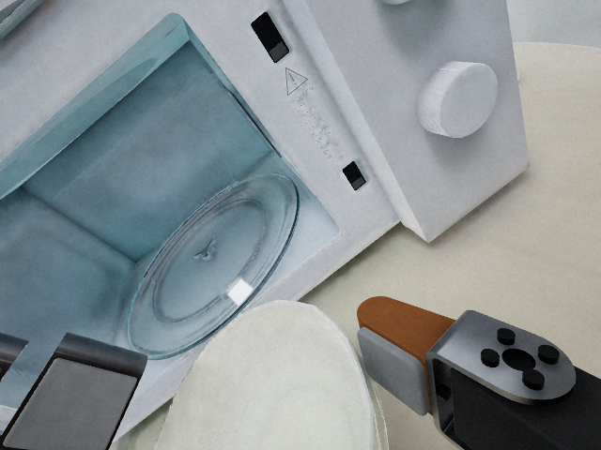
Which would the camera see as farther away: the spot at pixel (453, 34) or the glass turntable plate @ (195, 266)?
the glass turntable plate @ (195, 266)
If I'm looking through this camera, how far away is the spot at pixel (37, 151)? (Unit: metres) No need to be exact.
0.32m
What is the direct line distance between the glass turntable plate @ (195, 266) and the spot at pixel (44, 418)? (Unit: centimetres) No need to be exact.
24cm
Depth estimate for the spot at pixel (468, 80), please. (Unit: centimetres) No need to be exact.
15cm
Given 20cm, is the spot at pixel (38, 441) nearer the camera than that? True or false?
true
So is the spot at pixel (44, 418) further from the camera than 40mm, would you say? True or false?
true
